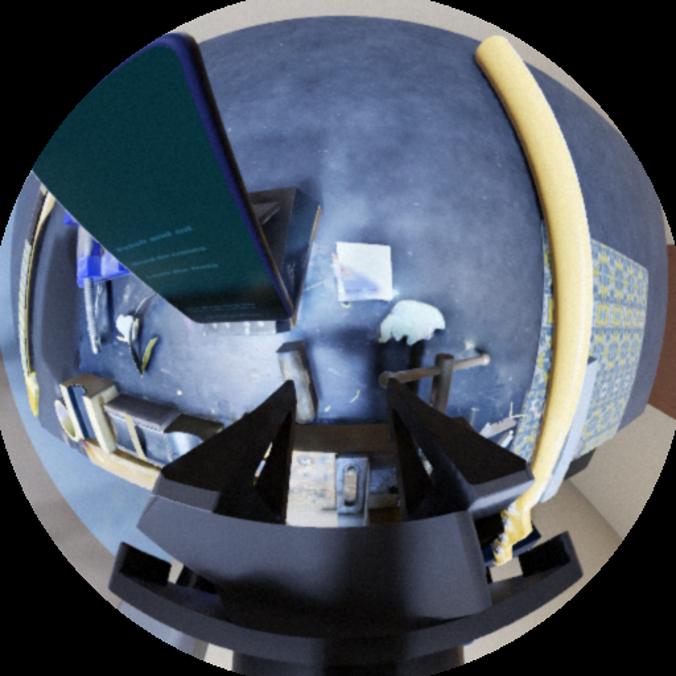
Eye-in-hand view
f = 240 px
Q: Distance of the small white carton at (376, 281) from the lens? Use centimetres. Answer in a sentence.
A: The distance between the lens and the small white carton at (376, 281) is 18.3 cm.
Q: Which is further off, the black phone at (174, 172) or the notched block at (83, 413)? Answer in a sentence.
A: Of the pair the black phone at (174, 172) and the notched block at (83, 413), the one farther out is the notched block.
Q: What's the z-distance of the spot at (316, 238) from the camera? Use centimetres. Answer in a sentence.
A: From the viewpoint of this photo, the spot at (316, 238) is 19.2 cm away.
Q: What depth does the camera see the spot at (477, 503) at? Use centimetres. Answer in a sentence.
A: The range from the camera to the spot at (477, 503) is 3.6 cm.
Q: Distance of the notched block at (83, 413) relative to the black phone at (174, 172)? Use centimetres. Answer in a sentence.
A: The distance separating the black phone at (174, 172) and the notched block at (83, 413) is roughly 38.3 cm.
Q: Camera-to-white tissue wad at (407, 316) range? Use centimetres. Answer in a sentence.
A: The picture puts the white tissue wad at (407, 316) at a depth of 19.3 cm.
